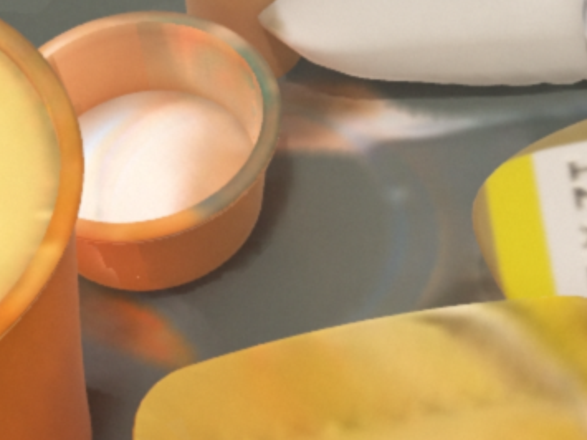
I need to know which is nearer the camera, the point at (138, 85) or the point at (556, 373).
The point at (556, 373)
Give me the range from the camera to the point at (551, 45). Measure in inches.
Roughly 45.5 in
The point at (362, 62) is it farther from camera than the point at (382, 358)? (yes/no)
Yes
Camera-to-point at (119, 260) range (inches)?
Roughly 43.4 in
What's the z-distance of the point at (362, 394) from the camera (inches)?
Roughly 39.4 in
